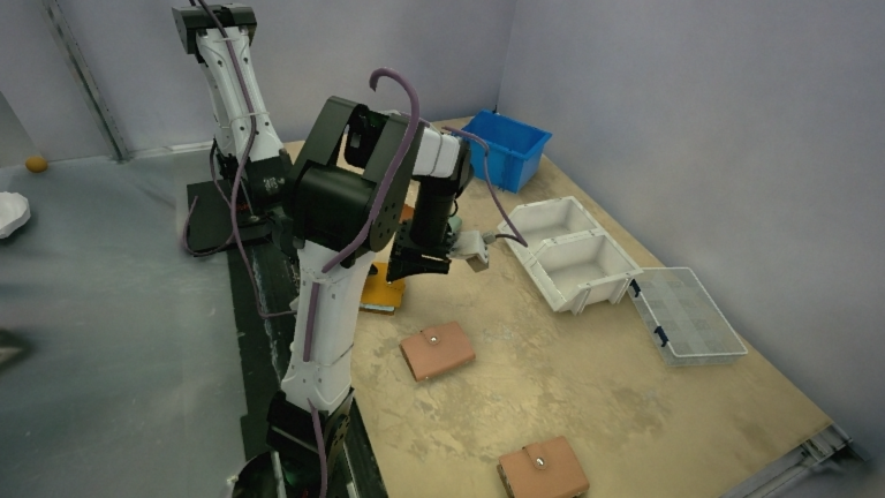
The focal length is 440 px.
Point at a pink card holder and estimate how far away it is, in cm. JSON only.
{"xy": [446, 353], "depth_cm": 71.5}
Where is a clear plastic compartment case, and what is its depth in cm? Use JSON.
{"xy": [663, 303], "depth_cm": 81.2}
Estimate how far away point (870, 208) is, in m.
0.615
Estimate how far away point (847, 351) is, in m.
0.682
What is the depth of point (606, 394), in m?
0.708
